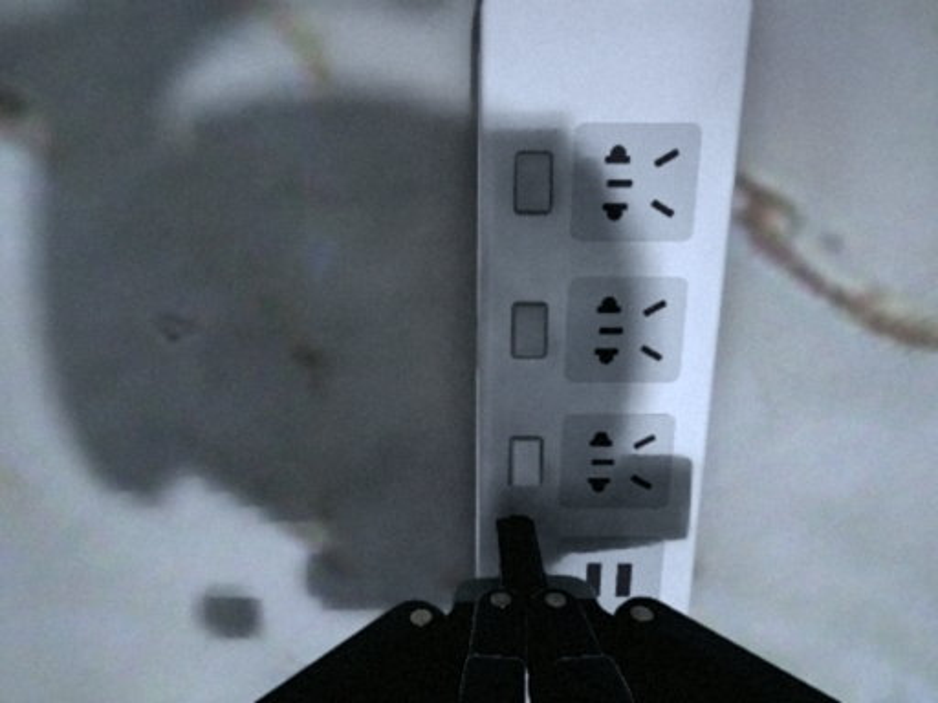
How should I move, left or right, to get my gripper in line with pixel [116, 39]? Left
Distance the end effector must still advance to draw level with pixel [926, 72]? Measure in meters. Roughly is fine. 0.04 m
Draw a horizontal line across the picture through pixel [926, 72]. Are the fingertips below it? Yes
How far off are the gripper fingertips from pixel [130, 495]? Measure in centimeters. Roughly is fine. 15 cm
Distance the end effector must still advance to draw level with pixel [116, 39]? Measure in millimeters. 37 mm
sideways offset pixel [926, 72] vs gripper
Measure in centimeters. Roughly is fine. Right 13 cm
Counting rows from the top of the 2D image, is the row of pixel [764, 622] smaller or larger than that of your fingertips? Larger
